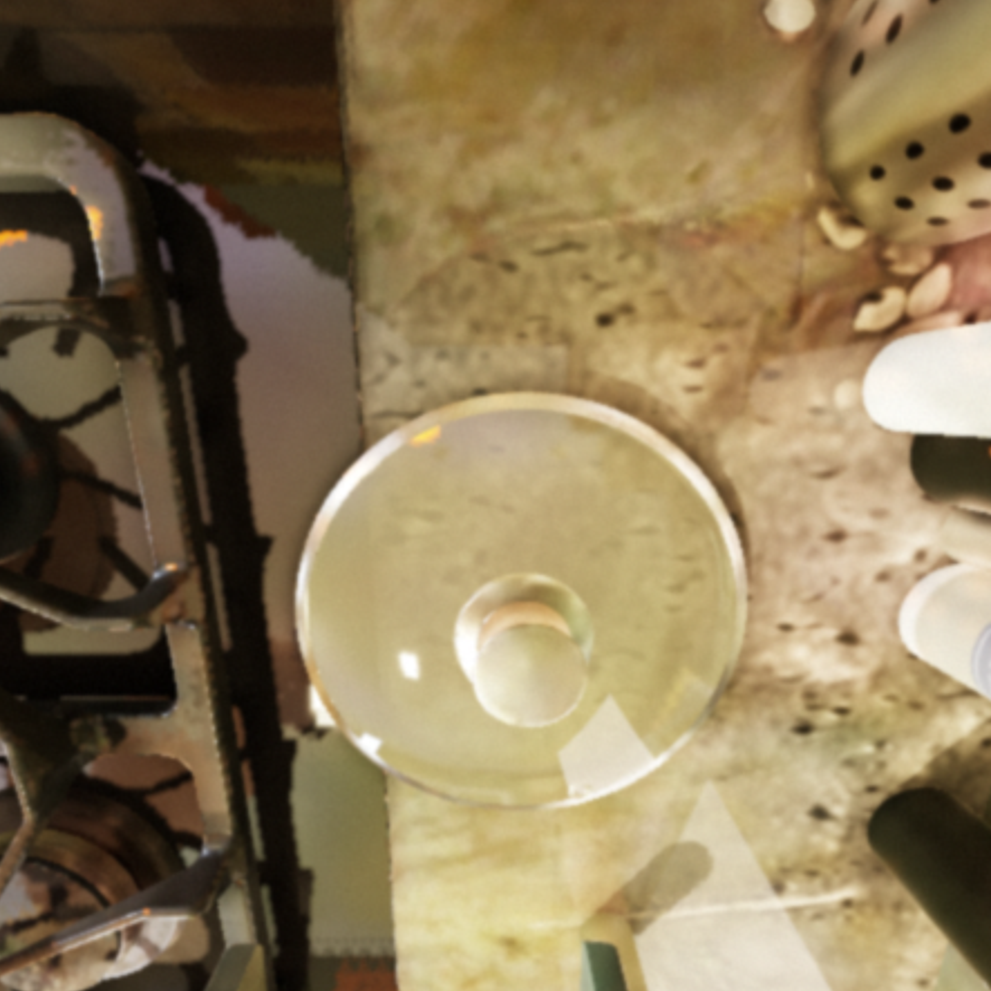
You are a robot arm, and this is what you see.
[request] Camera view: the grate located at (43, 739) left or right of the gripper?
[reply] left
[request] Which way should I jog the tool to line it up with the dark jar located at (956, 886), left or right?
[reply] right
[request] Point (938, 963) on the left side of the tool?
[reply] no
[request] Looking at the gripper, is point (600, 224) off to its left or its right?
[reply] right
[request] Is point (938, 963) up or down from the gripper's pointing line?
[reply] down
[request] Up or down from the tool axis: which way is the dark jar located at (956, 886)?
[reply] down
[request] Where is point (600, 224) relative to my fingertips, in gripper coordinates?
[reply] right: 2.2 inches, up: 7.1 inches and forward: 5.0 inches
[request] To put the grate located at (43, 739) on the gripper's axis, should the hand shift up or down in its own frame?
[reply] down
